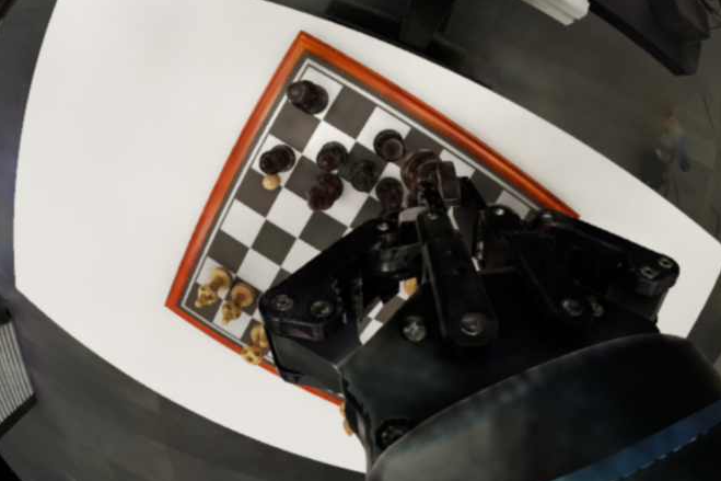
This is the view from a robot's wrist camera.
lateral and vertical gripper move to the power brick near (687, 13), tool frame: right: 30.5 centimetres; up: 15.4 centimetres
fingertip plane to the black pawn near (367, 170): 12.4 centimetres
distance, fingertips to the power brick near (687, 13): 36.5 centimetres
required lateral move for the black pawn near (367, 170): left
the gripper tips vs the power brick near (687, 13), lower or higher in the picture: lower
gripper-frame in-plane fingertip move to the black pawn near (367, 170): left: 3.6 centimetres; down: 3.1 centimetres
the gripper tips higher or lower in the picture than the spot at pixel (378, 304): higher
